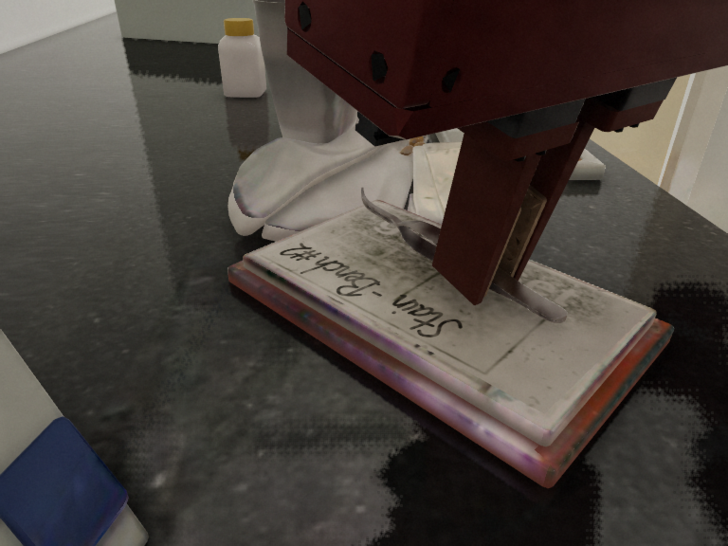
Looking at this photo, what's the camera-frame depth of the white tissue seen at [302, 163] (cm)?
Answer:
30.1
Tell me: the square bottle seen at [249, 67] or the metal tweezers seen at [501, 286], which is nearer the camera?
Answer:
metal tweezers
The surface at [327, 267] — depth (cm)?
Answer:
22.1
